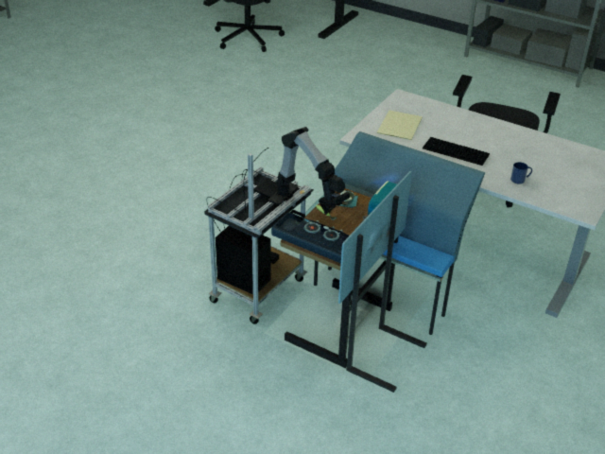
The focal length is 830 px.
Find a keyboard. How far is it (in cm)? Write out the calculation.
Position in the image: (435, 148)
Endpoints: (426, 142), (486, 159)
Span in the image = sqrt((486 - 426)^2 + (159 - 142)^2) = 62 px
True span ≈ 35.8 cm
Distance = focal length * true span / span in the image = 830 * 35.8 / 62 = 479.3 cm
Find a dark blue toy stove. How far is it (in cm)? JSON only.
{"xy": [331, 242], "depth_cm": 405.5}
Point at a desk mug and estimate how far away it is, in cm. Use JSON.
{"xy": [521, 166], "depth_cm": 453.5}
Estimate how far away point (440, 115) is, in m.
5.088
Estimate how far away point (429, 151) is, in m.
4.761
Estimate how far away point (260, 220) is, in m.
4.318
